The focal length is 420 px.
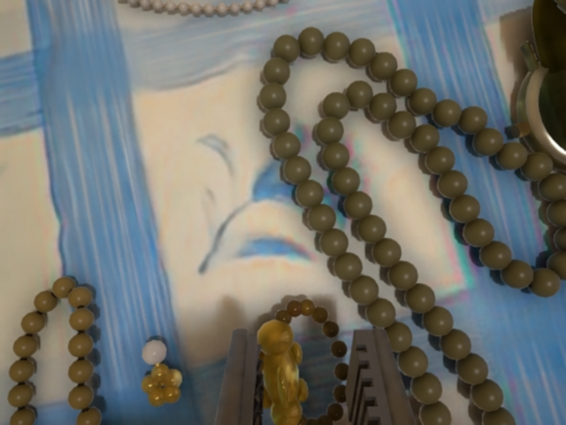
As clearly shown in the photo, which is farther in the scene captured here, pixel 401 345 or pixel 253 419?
pixel 401 345

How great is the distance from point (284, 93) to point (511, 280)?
8.7cm

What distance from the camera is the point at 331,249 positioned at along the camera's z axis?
0.401ft

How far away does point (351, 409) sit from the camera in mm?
98

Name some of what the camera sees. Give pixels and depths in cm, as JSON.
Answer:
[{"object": "dark green bead necklace", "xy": [538, 163], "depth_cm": 12.5}, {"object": "brown bead necklace", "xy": [67, 289], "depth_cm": 12.3}, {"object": "thin bead necklace", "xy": [248, 4], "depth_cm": 13.5}]

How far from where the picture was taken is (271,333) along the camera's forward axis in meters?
0.116

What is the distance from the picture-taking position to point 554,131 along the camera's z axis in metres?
0.126

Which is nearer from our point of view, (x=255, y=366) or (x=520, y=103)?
(x=255, y=366)

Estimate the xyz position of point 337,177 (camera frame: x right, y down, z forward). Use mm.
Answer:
(16, -10, 125)

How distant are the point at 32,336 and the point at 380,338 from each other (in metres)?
0.100

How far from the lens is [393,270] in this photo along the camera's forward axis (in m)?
0.123

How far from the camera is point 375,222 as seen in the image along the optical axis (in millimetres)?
123

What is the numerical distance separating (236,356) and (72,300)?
0.059 meters

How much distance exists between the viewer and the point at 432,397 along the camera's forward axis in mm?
117

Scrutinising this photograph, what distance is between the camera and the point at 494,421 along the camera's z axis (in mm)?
117

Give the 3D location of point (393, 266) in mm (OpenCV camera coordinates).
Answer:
(32, 16, 124)

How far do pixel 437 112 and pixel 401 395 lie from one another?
3.34 inches
